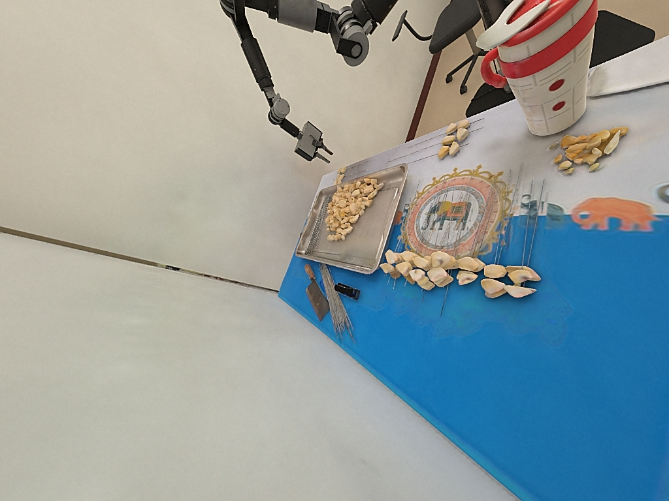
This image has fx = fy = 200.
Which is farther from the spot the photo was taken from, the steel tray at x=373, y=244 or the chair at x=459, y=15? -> Comparing the steel tray at x=373, y=244 with the chair at x=459, y=15, the object at greater depth is the chair.
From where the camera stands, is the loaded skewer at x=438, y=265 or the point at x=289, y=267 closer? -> Between the point at x=289, y=267 and the loaded skewer at x=438, y=265, the nearer to the camera turns out to be the loaded skewer at x=438, y=265.
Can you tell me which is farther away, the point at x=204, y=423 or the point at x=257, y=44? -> Looking at the point at x=204, y=423 and the point at x=257, y=44, the one further back is the point at x=257, y=44.
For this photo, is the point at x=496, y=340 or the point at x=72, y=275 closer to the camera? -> Between the point at x=72, y=275 and the point at x=496, y=340, the nearer to the camera turns out to be the point at x=496, y=340.
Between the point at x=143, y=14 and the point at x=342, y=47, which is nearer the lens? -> Looking at the point at x=342, y=47 and the point at x=143, y=14, what sits nearer the lens is the point at x=342, y=47.
